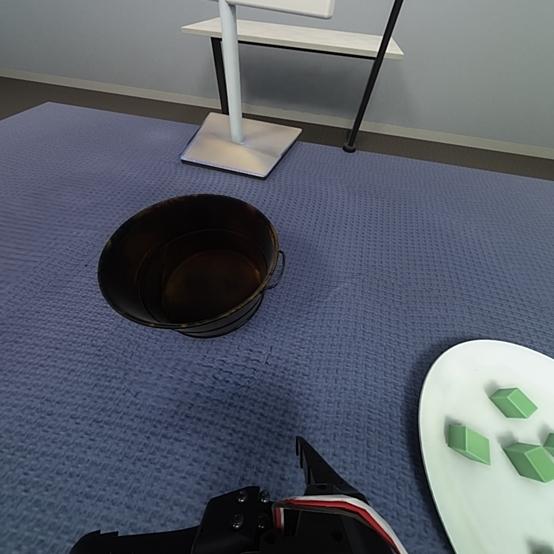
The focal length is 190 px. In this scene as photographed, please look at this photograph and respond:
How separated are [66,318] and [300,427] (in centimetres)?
30.2

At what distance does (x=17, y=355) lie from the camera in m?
0.211

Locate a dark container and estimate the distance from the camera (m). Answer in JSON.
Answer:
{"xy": [172, 271], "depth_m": 0.278}

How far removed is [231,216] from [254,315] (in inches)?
5.37

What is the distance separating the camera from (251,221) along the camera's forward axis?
245 mm

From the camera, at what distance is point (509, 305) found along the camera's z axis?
0.278 m

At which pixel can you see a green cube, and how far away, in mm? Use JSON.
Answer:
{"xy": [480, 450], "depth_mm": 169}

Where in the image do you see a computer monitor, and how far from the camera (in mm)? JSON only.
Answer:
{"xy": [230, 149], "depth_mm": 449}

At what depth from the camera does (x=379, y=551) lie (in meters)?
0.072

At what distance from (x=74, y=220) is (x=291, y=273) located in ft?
1.236

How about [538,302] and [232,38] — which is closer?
[538,302]

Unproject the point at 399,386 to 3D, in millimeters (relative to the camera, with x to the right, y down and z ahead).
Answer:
(137, 123, 214)

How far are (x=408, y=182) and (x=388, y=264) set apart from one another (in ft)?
0.871

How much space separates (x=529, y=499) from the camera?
168mm

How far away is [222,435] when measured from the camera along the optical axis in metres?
0.183

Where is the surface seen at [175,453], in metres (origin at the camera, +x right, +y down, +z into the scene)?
(-0.093, 0.162, 0.175)

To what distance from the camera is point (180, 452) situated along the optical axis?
0.176 metres

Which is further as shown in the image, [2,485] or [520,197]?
[520,197]

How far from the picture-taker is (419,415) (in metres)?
0.184

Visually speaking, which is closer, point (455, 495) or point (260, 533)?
point (260, 533)
